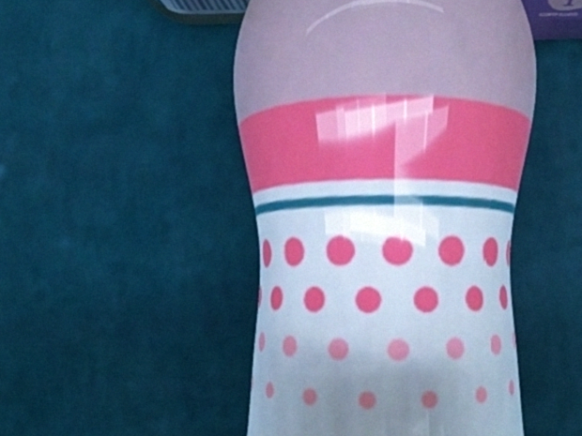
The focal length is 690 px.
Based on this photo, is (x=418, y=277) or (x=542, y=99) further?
(x=542, y=99)

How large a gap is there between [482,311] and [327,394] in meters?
0.04

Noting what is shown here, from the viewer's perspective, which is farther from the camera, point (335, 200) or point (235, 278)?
point (235, 278)

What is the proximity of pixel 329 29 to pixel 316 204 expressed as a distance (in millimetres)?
33

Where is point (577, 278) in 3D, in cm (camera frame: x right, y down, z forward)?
(7.9, 1.6, 18.4)

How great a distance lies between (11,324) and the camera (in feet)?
0.66

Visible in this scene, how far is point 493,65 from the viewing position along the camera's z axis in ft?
0.44

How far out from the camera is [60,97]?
204mm

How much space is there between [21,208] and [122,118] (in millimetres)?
38

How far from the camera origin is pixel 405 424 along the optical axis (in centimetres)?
12.6

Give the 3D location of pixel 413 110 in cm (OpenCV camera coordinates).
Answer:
(2.3, -2.0, 12.9)

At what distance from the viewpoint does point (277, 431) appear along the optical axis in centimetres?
13.7

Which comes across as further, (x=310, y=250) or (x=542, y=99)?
(x=542, y=99)

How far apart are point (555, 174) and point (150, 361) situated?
124mm

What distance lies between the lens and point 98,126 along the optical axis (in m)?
0.20

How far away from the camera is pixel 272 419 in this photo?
5.48 inches

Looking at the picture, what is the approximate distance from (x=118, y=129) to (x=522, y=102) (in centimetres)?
11.3

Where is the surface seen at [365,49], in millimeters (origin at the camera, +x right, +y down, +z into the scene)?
(14, -31, 130)

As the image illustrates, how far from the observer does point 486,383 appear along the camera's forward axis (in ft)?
0.43

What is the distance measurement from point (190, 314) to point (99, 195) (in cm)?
4.2

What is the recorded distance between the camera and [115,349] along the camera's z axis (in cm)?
19.6
